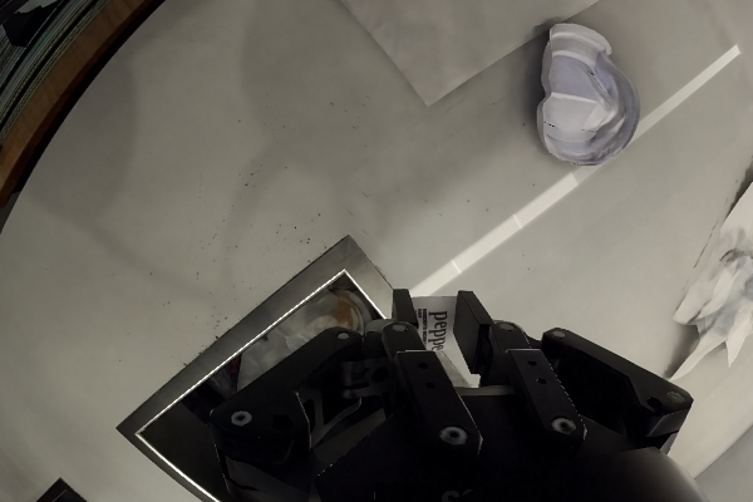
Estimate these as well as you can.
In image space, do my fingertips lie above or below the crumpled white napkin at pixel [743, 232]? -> In the 2D image, the fingertips are below the crumpled white napkin at pixel [743, 232].
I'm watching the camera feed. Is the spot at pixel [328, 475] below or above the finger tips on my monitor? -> The spot at pixel [328, 475] appears below the finger tips in the photo.
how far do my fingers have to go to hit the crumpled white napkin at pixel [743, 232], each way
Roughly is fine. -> Should be 12 in to the right, 1 in up and 3 in forward.
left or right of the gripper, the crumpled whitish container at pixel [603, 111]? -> Right!
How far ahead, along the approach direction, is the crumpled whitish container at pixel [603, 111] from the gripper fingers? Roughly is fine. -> Looks like 2 in.
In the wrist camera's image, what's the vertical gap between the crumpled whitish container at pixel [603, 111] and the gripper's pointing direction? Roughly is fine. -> Looks like 4 in up.
